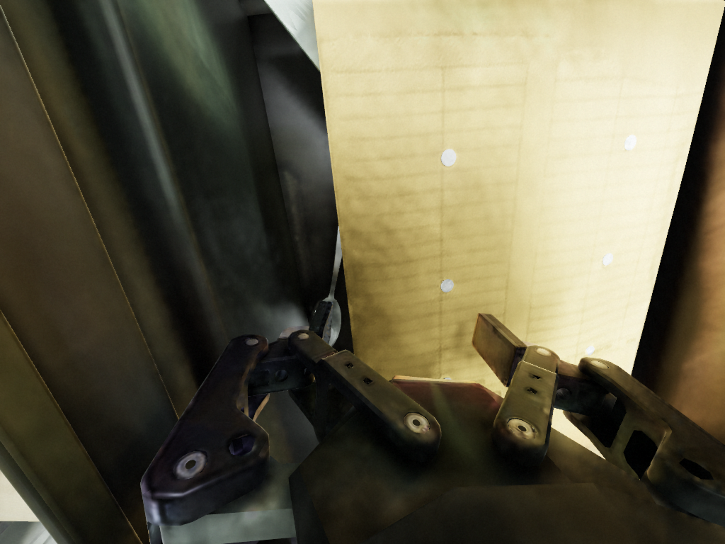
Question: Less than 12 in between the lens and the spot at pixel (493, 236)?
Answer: Yep.

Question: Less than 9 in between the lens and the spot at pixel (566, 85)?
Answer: Yep.

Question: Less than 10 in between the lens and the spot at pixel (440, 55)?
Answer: Yep.

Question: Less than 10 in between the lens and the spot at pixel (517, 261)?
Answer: Yep.

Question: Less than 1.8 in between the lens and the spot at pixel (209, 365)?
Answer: Nope.

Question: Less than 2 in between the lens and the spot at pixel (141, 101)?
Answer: Nope.

